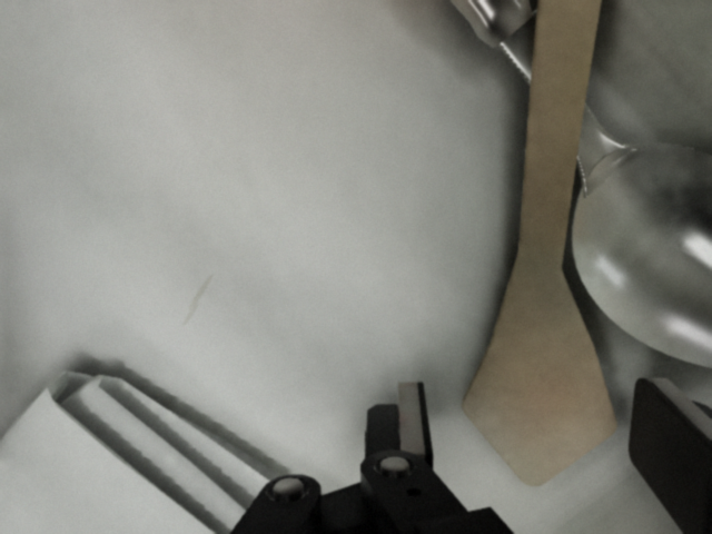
The range from the camera to the spot at (447, 282) is 161 millimeters.
From the viewpoint of this photo, the wooden utensil at (554, 359) is 161 millimeters away.
The image puts the spot at (251, 180) at a depth of 154 millimeters.
The spot at (213, 1) is at a depth of 142 millimeters.
The distance from the camera to the spot at (345, 392) is 171 millimeters.
Of the spot at (487, 446) and the spot at (387, 167), the one in front from the camera's view is the spot at (387, 167).
As far as I can tell, the spot at (463, 216) is 155 millimeters from the camera.
